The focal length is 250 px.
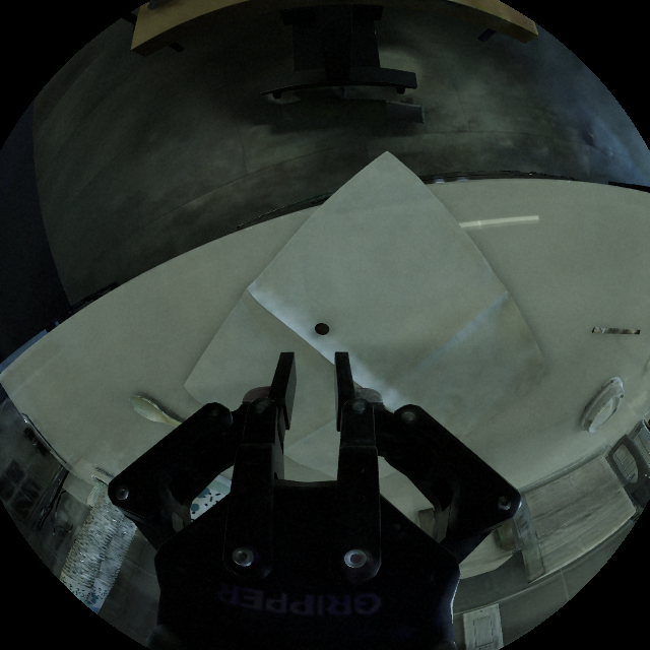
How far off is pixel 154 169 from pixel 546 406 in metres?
1.461

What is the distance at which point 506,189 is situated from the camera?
0.117 m

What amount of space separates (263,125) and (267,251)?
0.977 m

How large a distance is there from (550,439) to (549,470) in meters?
0.142

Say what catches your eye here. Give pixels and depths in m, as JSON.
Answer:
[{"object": "spoon", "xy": [146, 411], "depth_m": 0.230}, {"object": "rectangular container", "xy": [529, 522], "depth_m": 0.233}]

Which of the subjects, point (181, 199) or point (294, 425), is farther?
point (181, 199)

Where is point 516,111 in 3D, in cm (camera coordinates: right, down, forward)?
(83.9, -93.7, 59.4)

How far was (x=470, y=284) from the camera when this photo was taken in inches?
5.72

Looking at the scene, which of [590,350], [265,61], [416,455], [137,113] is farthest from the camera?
[137,113]

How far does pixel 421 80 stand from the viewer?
61.6cm

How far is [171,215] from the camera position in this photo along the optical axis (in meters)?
0.939

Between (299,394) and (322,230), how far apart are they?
123mm

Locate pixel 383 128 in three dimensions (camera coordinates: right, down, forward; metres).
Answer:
(0.221, -0.742, 0.742)

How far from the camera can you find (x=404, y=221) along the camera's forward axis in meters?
0.134

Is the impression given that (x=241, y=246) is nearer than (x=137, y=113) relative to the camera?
Yes

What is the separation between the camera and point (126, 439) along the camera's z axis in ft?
0.940

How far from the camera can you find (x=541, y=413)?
0.661 ft

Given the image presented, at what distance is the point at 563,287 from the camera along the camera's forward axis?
0.457ft
